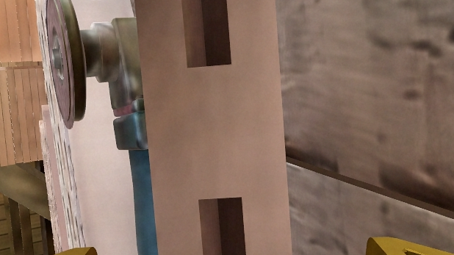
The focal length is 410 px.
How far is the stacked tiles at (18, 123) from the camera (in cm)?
136.1
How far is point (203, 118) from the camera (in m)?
0.068
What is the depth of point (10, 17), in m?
1.326
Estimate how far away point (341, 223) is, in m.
0.176
